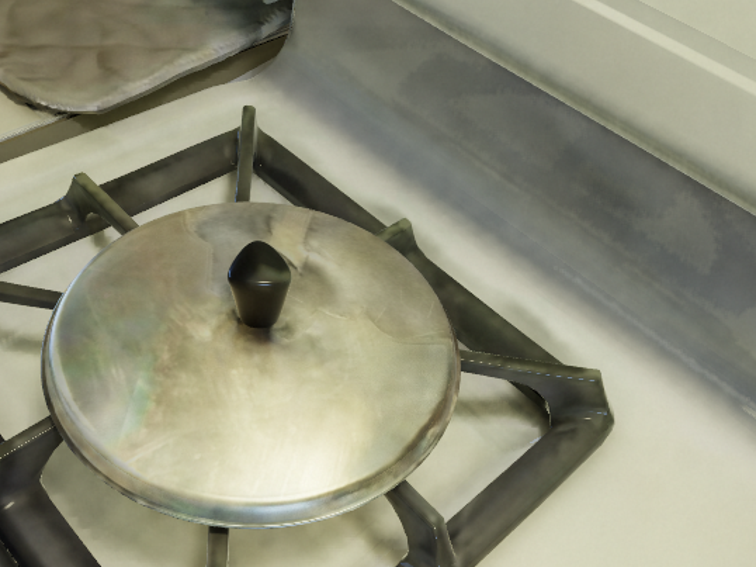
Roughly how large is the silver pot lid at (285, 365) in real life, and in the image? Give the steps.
Actual size ~ 15.4 cm
Edge pixels: (40, 365), (460, 365)
Apparent size = 460 - 40 = 420 px
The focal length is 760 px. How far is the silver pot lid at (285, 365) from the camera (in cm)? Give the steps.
Distance = focal length * actual size / apparent size = 760 * 15.4 / 420 = 27.9 cm
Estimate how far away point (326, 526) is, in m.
0.322
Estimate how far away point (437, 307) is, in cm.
31.0
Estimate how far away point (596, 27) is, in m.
0.266
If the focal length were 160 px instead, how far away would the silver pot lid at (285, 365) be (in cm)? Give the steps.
Distance = focal length * actual size / apparent size = 160 * 15.4 / 420 = 5.9 cm
